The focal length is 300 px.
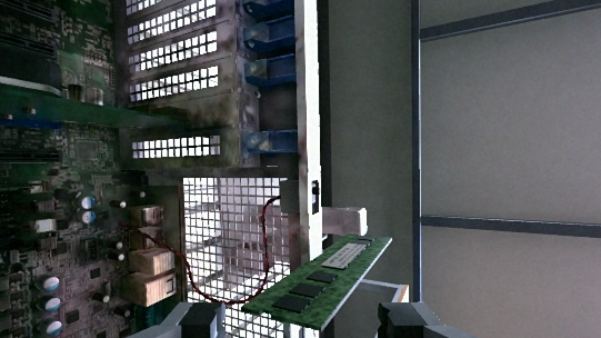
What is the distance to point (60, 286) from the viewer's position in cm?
18.6

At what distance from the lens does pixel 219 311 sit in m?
0.095

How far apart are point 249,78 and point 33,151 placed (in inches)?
5.19

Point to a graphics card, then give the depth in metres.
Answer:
(21, 81), 0.116 metres

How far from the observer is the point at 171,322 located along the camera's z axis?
85mm

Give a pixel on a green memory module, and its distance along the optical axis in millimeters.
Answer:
(329, 287), 125 millimeters

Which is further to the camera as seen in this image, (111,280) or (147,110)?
(111,280)

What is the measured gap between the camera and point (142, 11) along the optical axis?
0.208 metres

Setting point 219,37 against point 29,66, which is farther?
point 219,37

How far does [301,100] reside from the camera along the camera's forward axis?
0.521 feet

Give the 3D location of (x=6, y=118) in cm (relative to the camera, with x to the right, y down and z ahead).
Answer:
(-14.4, -2.5, 14.7)

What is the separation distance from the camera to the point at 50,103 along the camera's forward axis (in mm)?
130

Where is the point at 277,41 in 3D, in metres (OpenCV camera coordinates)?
(-0.013, -0.071, 0.170)

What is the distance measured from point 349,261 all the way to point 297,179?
55 millimetres

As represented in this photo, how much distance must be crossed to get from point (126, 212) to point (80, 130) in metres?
0.065

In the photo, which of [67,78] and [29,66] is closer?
[29,66]

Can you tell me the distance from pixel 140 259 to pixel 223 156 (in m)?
0.110

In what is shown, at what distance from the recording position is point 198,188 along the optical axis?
1.033ft

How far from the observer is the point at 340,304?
110 millimetres
